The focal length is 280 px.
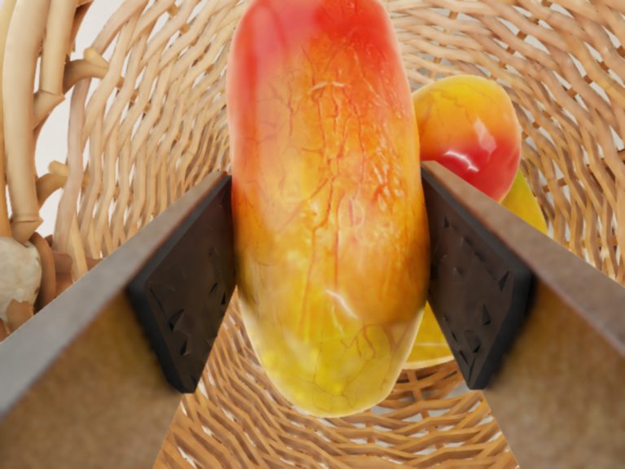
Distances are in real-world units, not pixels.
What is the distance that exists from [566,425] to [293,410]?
0.393 feet

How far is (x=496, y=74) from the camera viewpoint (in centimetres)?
12.5

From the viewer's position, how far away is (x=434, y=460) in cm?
10.8

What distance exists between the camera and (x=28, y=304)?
55mm

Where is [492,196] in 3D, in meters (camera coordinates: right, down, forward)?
(0.064, -0.013, 0.100)

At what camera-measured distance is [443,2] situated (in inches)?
4.40

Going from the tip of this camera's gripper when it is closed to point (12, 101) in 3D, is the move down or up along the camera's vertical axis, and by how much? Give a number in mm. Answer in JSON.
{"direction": "up", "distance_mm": 20}

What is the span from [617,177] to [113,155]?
0.557 ft

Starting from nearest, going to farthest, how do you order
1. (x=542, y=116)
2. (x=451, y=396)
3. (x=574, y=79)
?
(x=574, y=79) → (x=542, y=116) → (x=451, y=396)

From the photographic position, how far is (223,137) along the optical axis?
0.460 feet

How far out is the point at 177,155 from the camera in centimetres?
11.2

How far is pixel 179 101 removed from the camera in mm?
105

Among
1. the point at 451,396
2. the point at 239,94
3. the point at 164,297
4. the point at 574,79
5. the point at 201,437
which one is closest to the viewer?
the point at 164,297

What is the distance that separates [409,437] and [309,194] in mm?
128

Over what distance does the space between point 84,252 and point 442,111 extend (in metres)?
0.113

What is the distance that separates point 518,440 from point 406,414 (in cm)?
11.3

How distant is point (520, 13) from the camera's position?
4.08 inches

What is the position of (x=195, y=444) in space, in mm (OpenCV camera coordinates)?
(-32, 59, 78)

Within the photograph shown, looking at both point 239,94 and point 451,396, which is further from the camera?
point 451,396

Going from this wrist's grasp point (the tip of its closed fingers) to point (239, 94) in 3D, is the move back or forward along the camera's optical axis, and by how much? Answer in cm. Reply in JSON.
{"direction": "back", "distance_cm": 1.7}

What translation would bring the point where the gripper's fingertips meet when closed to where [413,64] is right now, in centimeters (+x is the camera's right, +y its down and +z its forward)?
(4.9, -8.1, 6.7)

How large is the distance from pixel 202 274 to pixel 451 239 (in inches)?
1.75

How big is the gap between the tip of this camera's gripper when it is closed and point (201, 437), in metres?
0.075

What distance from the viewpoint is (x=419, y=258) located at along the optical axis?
0.053m

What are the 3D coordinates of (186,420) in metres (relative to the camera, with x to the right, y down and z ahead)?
(-0.037, 0.055, 0.084)

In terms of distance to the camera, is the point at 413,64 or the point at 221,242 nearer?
the point at 221,242

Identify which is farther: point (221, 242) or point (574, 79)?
point (574, 79)
